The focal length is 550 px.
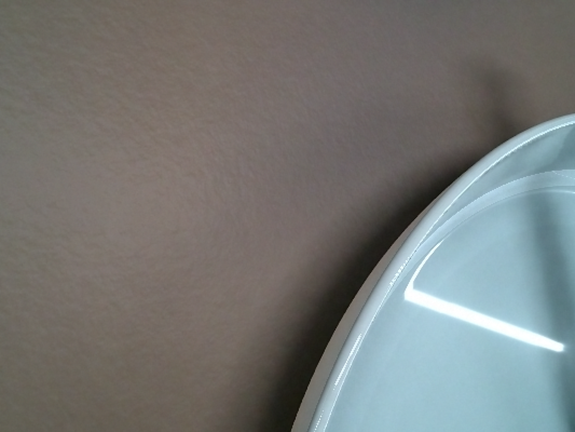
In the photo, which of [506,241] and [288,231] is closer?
[288,231]

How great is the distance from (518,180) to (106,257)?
8.8cm

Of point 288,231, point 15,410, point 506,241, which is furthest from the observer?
point 506,241

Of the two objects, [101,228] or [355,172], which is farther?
[355,172]

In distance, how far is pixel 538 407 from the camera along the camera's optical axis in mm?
122

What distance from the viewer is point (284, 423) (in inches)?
3.75

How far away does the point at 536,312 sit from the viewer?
0.12 metres

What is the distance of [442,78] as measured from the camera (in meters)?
0.12

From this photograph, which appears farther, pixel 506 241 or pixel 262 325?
pixel 506 241

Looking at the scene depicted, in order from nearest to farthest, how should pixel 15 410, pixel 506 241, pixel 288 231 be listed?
pixel 15 410 → pixel 288 231 → pixel 506 241

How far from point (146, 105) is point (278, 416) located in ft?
0.19

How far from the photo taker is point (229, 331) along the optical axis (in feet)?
0.30

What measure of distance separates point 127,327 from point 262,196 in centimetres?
3.1

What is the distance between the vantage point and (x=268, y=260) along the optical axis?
3.77 inches

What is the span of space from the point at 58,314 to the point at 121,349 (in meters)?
0.01

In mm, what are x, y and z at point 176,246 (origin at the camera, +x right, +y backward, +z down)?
(-18, -88, 5)

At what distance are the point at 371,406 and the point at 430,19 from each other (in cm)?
8.2

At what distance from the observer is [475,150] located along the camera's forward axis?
124 millimetres

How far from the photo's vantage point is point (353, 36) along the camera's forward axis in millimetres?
108

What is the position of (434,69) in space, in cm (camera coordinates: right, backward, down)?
(3.2, -11.9, -3.2)

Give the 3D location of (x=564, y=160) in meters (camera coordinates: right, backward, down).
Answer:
(0.063, -0.124, -0.013)

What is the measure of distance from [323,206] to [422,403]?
42 mm

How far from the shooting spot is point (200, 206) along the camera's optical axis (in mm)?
90
